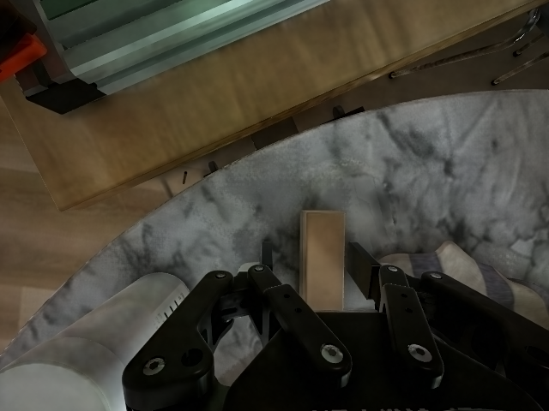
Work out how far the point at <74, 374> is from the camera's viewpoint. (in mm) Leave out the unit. 80
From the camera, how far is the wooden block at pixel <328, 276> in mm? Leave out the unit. 146
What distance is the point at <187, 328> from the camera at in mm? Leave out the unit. 76
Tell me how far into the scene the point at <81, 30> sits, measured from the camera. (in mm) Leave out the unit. 151
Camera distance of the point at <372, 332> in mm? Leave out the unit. 79
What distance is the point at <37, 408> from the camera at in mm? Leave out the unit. 80
